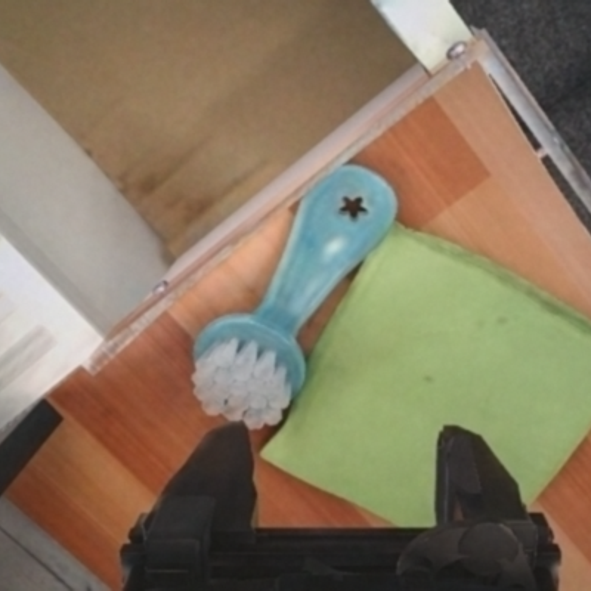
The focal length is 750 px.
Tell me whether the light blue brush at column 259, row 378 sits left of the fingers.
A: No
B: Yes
B

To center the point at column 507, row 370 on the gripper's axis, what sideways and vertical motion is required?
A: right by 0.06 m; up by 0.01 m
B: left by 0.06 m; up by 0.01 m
A

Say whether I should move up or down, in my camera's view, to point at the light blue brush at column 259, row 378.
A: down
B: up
B

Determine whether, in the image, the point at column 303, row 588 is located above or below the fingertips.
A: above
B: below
B

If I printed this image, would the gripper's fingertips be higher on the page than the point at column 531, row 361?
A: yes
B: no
B

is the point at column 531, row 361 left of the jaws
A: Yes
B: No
B

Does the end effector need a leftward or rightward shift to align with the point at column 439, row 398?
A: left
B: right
B

